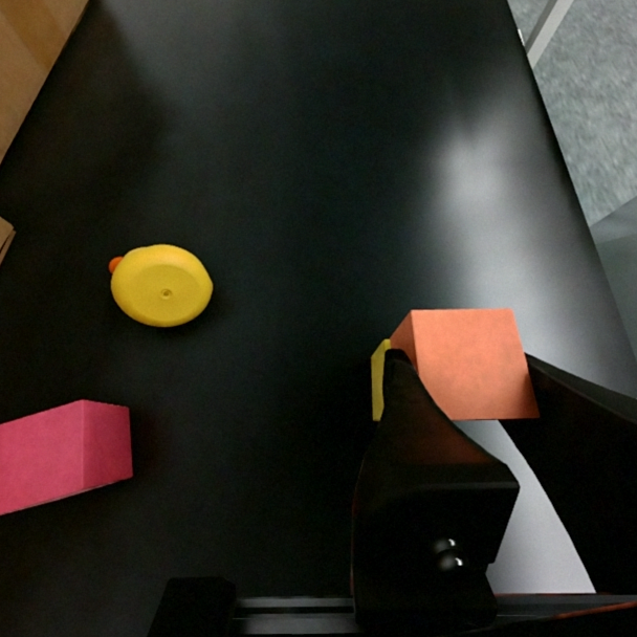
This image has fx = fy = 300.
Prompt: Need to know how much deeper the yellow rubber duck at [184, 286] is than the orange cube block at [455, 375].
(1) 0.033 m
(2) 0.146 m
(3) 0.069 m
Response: 3

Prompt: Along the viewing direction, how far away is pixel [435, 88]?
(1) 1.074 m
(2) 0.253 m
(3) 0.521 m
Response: 2

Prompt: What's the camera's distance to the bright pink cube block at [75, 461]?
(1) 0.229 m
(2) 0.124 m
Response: 2

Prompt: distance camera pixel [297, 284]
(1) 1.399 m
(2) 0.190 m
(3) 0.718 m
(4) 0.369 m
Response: 2

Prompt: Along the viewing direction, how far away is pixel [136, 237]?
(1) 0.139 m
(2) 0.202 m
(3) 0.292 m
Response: 2

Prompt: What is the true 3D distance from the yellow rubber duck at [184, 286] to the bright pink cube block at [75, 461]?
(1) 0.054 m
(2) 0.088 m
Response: 2

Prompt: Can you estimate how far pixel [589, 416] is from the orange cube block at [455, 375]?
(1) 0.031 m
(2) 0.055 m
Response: 1

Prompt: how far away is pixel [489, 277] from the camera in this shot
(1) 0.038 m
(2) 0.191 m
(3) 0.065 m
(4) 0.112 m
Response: 2

